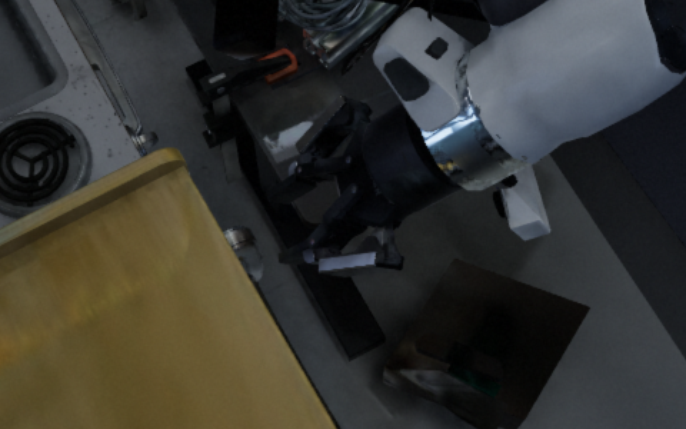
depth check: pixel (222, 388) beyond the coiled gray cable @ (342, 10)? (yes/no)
No.
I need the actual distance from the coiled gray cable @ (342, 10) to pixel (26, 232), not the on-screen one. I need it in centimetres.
48.3 centimetres.
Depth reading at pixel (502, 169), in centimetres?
72.1 centimetres.
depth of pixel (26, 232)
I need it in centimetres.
75.1 centimetres.
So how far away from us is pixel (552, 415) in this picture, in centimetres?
172.7 centimetres.
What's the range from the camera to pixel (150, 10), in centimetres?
199.8 centimetres.
